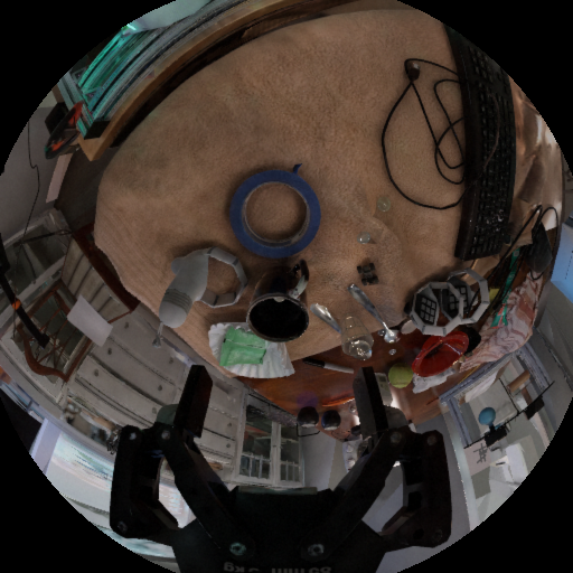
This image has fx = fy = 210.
Prompt: Quick one: lateral offset from the jaws to the light grey gadget located at x=188, y=293 in centimetres?
Response: Something like 10.8 cm left.

Prompt: How much space is there between your fingertips and the blue tape roll located at x=287, y=245 in centimetres?
Response: Something like 16.2 cm.

Prompt: Give the lateral move that would center the gripper on the surface at x=426, y=345. (Unit: centimetres)
Response: 31.9 cm right or so.

